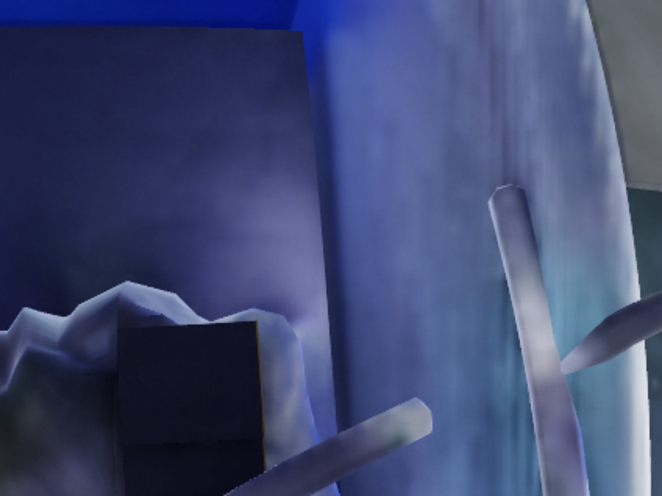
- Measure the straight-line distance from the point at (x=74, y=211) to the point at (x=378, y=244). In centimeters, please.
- 11.3 cm
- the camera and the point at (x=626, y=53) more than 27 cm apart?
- yes
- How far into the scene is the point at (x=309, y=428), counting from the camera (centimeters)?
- 16.7 cm
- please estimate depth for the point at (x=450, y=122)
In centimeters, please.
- 15.0 cm
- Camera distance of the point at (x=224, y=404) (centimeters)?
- 13.6 cm
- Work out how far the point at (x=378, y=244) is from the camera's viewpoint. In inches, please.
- 7.7 in
